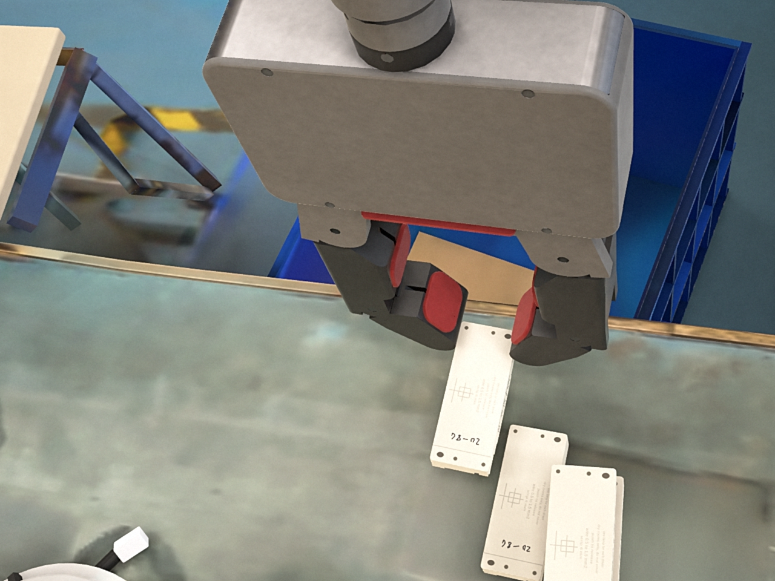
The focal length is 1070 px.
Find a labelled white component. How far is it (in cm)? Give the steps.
Pixel: (462, 436)
Edge pixels: (458, 470), (492, 326)
Apparent size = sqrt((492 - 458)^2 + (470 - 326)^2) = 148 px
Real size ≈ 9.4 cm
Distance from the camera = focal length * real size / apparent size = 1070 * 9.4 / 148 = 68.0 cm
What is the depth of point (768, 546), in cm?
63.9
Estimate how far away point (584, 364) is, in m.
0.709
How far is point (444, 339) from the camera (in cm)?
66.4
